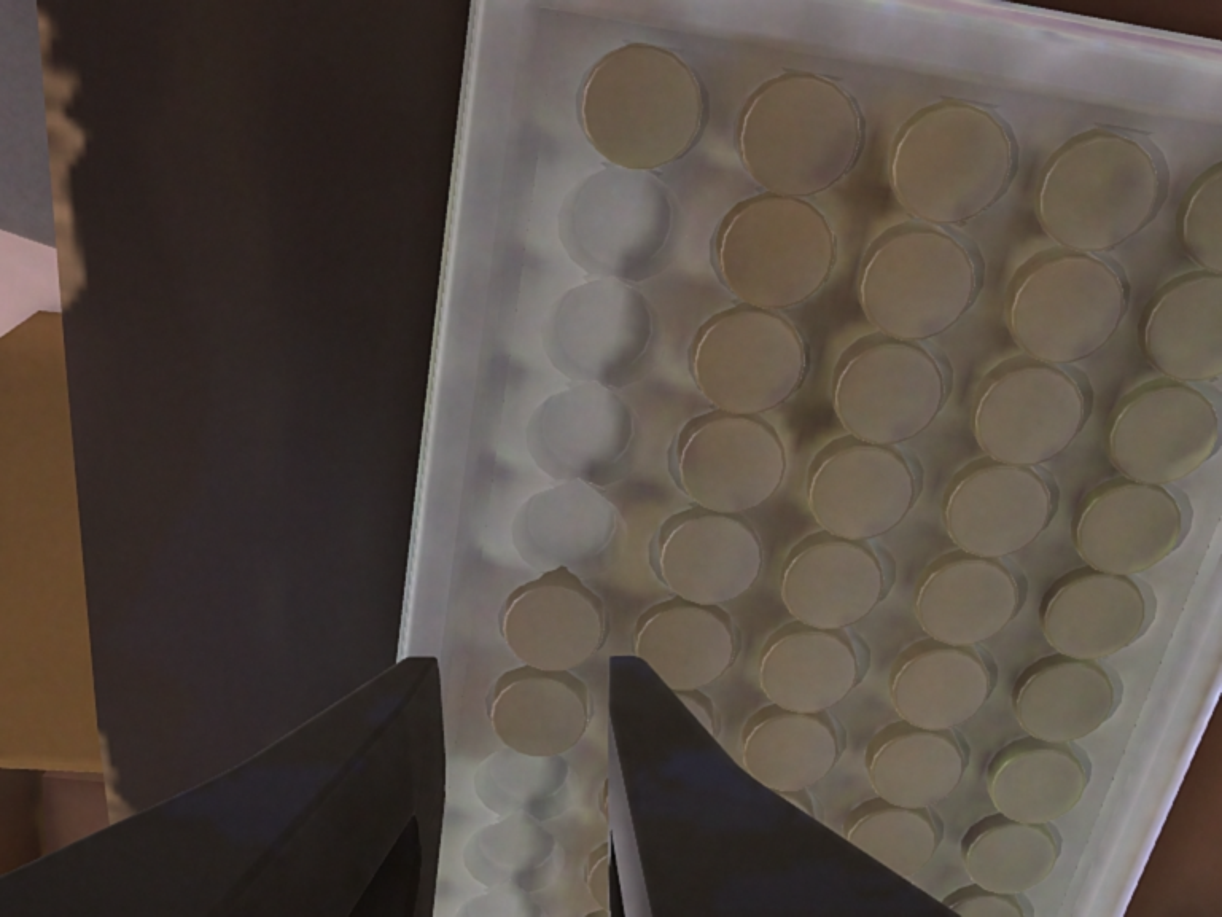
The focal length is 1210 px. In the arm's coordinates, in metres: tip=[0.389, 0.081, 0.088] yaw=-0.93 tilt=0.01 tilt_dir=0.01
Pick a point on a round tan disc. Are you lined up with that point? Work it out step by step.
Round tan disc: at (535, 628)
Where the gripper would land: (540, 569)
Gap right in the picture ≈ -0.001 m
Gap up in the picture ≈ -0.006 m
Picture right, in the arm's axes = (cos(yaw), sin(yaw)) = (cos(-0.93), sin(-0.93)) = (0.598, -0.802)
Picture up, in the arm's axes = (-sin(yaw), cos(yaw)) = (0.802, 0.598)
Move = gap right × picture right + gap up × picture up = -0.001 × (0.598, -0.802) + (-0.006) × (0.802, 0.598) = (-0.005, -0.003) m
Goal = tip + move = (0.389, 0.081) + (-0.005, -0.003) = (0.384, 0.078) m
Length of the move = √((-0.005)² + (-0.003)²) = 0.006 m
Lined up (within 0.02 m)? 0.006 < 0.02, so yes
